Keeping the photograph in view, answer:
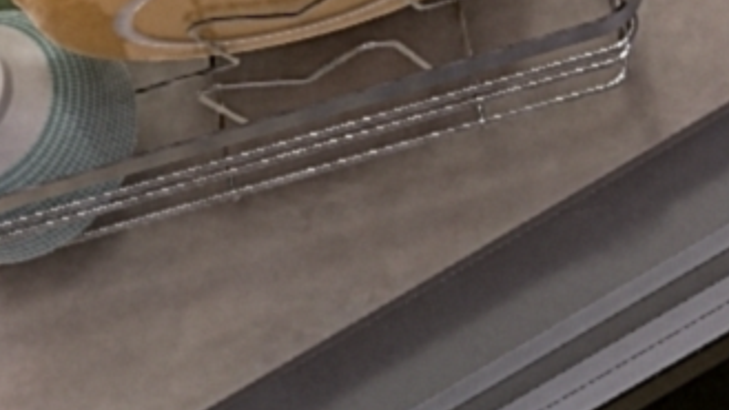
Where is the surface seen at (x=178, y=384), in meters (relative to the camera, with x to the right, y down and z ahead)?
(-0.077, 0.074, 0.800)

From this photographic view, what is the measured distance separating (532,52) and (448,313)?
0.609ft

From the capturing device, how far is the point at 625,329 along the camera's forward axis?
797mm

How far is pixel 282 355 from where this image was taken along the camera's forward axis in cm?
78.9

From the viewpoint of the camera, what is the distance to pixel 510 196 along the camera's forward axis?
78.1 cm

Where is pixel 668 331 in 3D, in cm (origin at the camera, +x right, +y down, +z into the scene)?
(12.5, 5.2, 79.1)

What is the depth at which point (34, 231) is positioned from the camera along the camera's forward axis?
78.1 cm

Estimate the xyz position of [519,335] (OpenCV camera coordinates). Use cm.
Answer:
(6.6, 5.6, 82.1)

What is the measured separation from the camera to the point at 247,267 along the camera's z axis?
80.7 centimetres

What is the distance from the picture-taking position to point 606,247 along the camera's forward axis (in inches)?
32.36

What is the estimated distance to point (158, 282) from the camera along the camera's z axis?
81.8 cm

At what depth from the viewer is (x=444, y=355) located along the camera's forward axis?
828 millimetres

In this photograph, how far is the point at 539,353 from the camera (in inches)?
31.69
